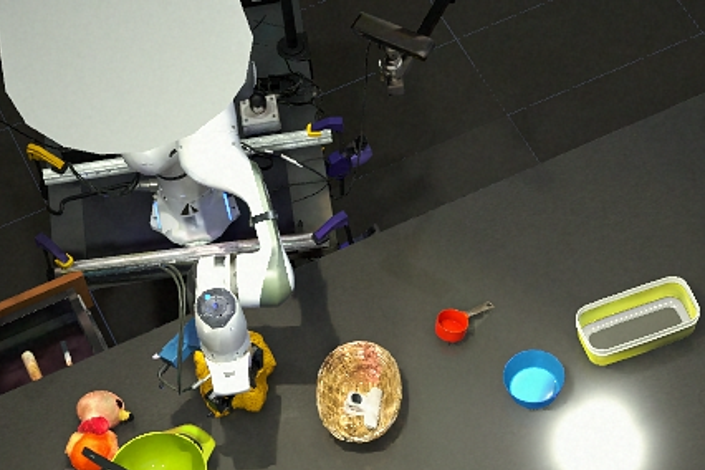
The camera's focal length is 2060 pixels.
Q1. Would a 0.2 meters slot accommodate the yellow rectangular container near <606, 330> widthwise? Answer in JSON.
A1. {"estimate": true}

Q2. what length is the yellow rectangular container near <606, 330>
Use metres. Answer in JSON.
A2. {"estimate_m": 0.25}

Q3. 0.07 meters: is the blue container near <545, 373> wider than that? Answer in JSON.
A3. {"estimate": true}

Q4. How far is the yellow rectangular container near <606, 330> to the lime green bowl near <159, 454>? Use metres. Answer in JSON.
A4. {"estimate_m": 0.91}

